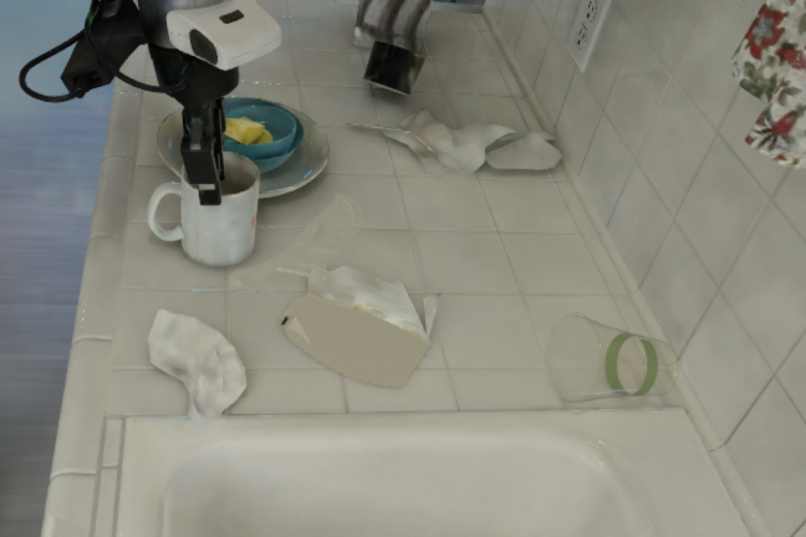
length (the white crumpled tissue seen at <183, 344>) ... 11 centimetres
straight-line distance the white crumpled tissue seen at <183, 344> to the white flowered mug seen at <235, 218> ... 16 centimetres
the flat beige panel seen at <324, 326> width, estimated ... 15 centimetres
